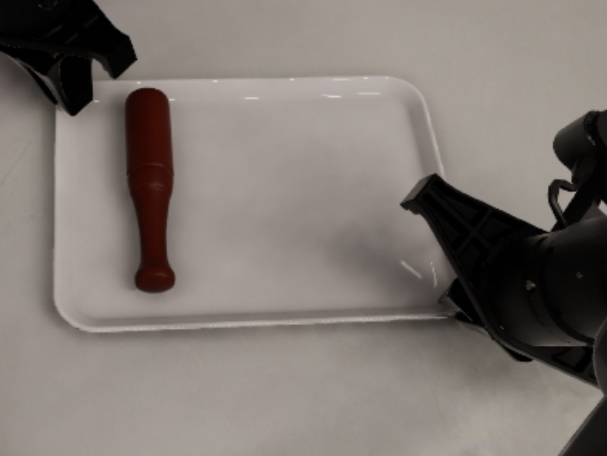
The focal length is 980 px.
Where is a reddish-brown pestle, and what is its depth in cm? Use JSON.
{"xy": [149, 207], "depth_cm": 60.8}
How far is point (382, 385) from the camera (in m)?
0.58
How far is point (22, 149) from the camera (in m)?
0.67
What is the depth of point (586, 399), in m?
0.58
